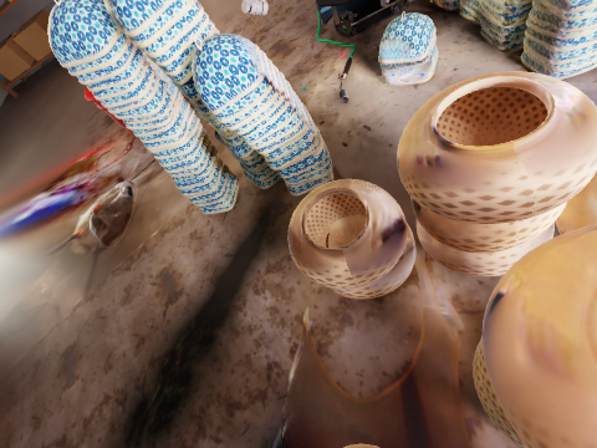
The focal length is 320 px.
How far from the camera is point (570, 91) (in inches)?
25.64

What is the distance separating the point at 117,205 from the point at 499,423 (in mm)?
2046

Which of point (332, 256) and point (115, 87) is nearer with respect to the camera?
point (332, 256)

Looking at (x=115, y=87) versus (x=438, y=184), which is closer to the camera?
(x=438, y=184)

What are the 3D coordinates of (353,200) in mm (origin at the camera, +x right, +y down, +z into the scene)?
(181, -79, 1110)

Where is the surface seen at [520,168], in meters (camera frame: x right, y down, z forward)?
(0.383, -0.097, 0.603)

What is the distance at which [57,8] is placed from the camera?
2.857 feet

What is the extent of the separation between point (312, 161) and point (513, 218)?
73.2cm

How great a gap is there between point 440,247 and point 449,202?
1.246 ft

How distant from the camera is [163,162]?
1381mm

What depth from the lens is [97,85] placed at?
102.0 centimetres

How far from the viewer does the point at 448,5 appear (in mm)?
1701

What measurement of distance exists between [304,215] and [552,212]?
23.21 inches

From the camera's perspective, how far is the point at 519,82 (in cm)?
68.1

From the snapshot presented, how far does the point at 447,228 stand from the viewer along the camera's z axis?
0.85 metres

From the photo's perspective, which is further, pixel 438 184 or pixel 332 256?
pixel 332 256

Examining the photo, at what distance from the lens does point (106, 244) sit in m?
1.86
